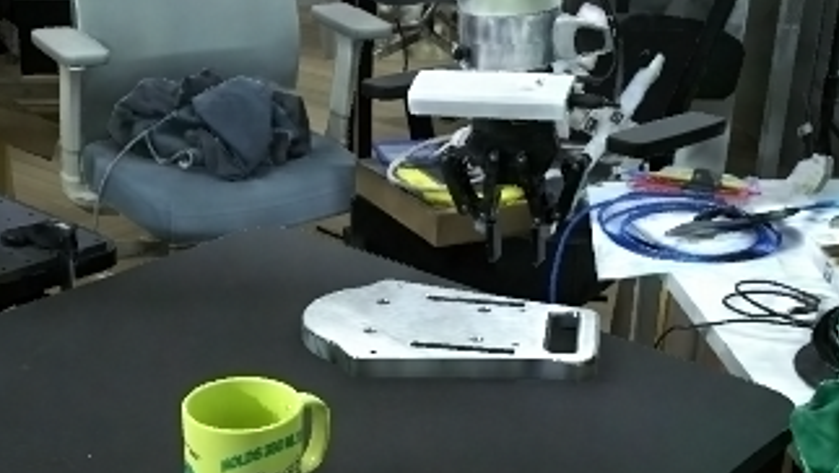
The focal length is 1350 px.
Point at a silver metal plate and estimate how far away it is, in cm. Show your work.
Location: (450, 339)
Edges: (301, 327), (599, 333)
Size in pixels = sqrt((599 - 301)**2 + (333 - 327)**2) = 298 px
True size ~ 28.1 cm
Depth = focal length * true size / size in pixels = 1350 * 28.1 / 298 = 127.3 cm
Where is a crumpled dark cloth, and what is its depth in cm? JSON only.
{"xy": [237, 133], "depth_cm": 254.2}
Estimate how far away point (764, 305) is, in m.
1.46
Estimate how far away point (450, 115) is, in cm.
110.2
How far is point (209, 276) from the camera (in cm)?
143.4
